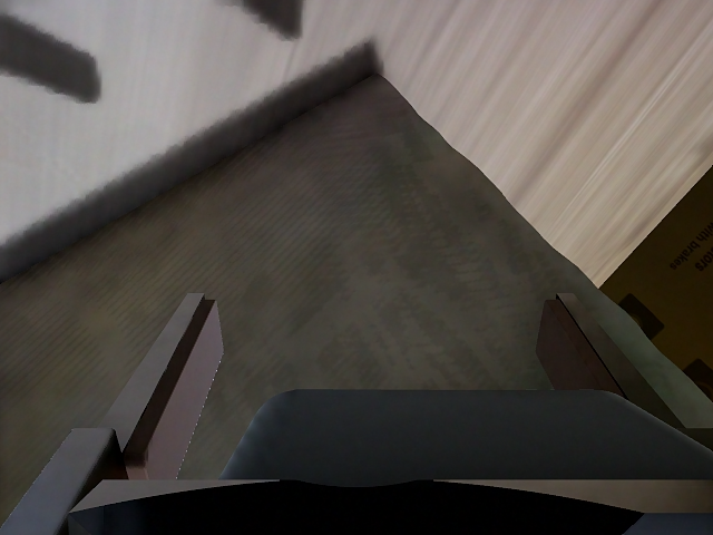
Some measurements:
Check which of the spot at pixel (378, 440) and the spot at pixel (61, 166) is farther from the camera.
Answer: The spot at pixel (61, 166).
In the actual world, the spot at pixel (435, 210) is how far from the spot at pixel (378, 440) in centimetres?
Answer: 16.0cm.
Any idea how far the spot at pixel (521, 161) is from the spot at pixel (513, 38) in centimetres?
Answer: 9.3cm.
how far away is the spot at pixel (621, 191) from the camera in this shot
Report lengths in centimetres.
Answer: 42.9cm.
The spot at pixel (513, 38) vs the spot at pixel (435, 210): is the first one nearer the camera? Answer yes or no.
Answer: No.
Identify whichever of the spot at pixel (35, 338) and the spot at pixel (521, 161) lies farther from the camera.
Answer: The spot at pixel (521, 161).
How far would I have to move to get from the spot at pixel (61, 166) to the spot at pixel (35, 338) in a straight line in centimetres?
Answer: 6.2cm.
